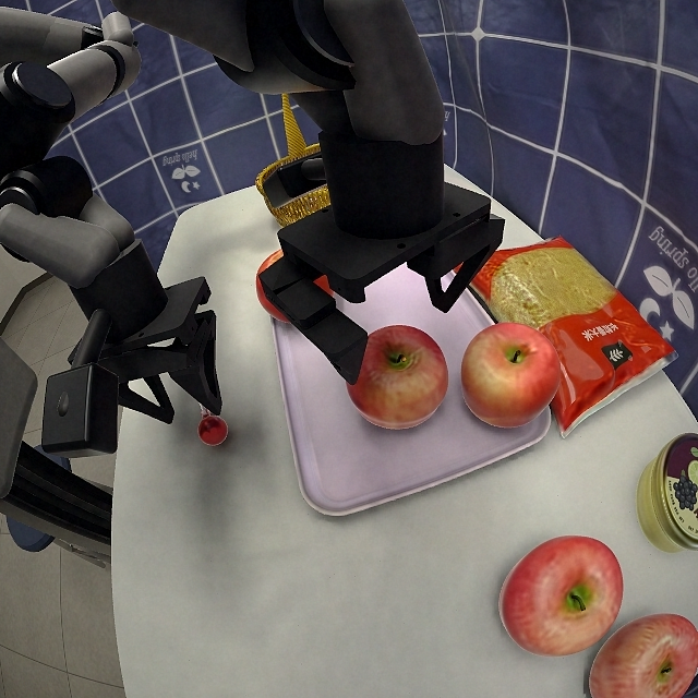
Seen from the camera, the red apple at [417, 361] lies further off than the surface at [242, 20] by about 7 in.
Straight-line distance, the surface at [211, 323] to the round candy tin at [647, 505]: 14 in.
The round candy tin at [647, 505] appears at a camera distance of 7 in.
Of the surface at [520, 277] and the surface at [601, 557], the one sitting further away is the surface at [520, 277].
